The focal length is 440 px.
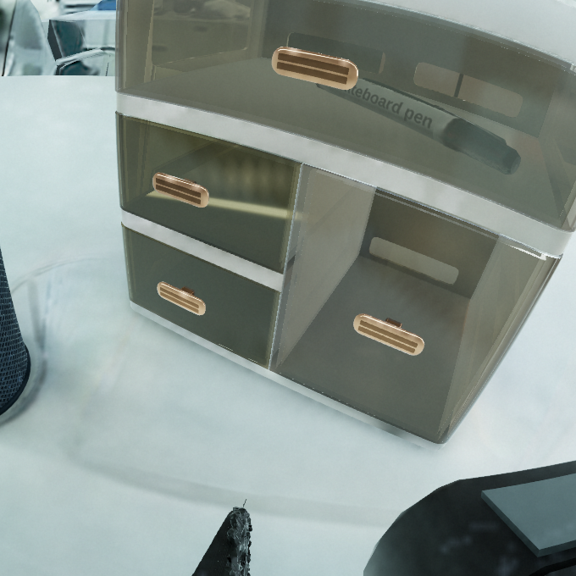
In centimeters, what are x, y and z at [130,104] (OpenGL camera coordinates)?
(-7.7, 9.0, -19.6)

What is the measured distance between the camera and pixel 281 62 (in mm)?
145

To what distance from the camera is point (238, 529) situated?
0.100 metres

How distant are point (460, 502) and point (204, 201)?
188mm

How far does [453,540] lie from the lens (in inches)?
0.71

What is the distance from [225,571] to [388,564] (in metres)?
0.082

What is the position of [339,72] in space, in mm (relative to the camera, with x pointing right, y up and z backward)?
(17, 73, -138)

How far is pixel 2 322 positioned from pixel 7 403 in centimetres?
4.9

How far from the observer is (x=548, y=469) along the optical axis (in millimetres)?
23

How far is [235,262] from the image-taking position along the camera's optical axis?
0.219 m

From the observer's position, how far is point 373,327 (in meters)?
0.190

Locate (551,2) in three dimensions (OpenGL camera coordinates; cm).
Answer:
(8.2, 8.9, -10.1)

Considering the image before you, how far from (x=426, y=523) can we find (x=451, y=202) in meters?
0.150

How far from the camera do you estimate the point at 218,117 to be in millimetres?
179

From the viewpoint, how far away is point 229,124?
0.588ft

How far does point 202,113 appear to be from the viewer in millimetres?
182
